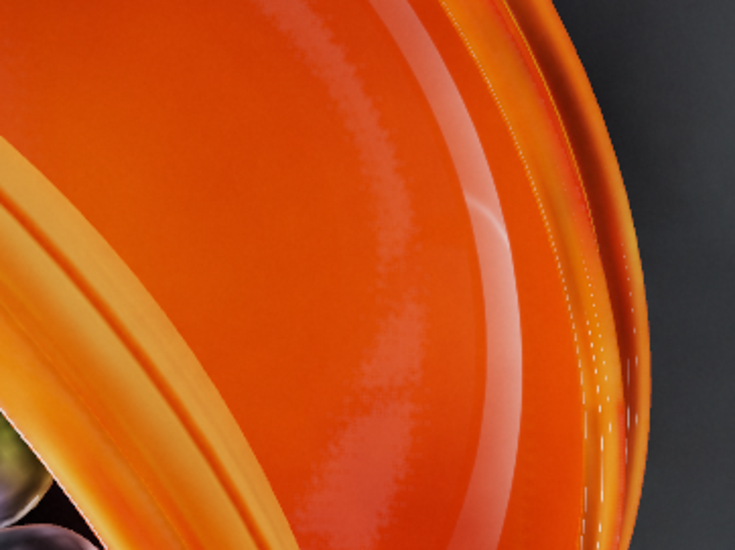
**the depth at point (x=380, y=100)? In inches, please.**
6.8 inches

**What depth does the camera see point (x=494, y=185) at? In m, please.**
0.162 metres

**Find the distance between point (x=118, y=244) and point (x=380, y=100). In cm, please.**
4.5 centimetres

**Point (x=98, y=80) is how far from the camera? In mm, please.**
189 millimetres

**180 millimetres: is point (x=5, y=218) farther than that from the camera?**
No

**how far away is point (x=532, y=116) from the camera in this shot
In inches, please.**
4.7 inches

